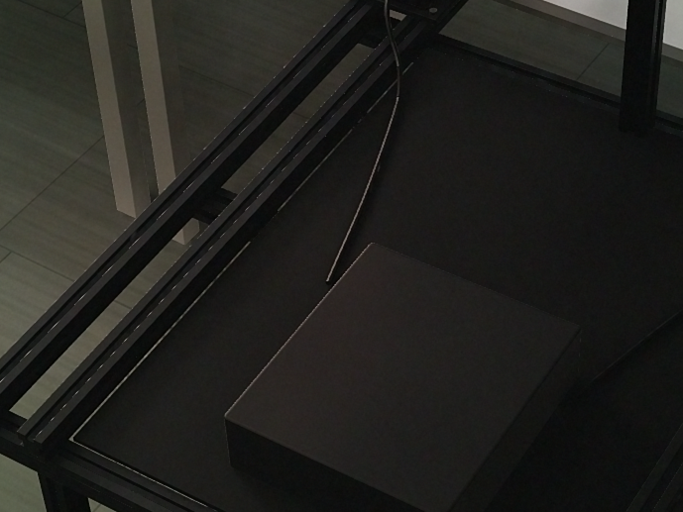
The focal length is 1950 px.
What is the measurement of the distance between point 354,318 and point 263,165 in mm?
1373

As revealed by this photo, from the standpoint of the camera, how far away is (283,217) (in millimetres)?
2035

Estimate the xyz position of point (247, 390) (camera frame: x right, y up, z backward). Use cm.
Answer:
(-8.6, -12.3, -177.5)

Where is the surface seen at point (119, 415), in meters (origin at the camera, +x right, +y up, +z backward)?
(-0.211, -0.151, -1.851)

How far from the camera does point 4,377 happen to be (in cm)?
185.9

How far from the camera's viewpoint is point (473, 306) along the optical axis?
1.837 meters

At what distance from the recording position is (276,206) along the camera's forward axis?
80.50 inches

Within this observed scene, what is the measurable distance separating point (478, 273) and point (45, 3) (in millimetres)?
1756

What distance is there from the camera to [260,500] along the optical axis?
177.2 centimetres

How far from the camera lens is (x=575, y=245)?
6.523 ft

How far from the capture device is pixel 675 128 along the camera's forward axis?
6.971ft

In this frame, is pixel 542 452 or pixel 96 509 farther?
pixel 96 509

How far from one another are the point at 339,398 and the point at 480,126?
1.561 ft

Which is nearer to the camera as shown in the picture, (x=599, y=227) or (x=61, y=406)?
(x=61, y=406)

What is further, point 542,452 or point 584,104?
point 584,104

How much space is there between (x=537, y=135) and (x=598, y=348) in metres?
0.315

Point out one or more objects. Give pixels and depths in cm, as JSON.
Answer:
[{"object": "wire", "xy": [367, 194], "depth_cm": 204.5}]

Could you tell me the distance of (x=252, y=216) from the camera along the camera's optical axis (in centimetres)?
200.5
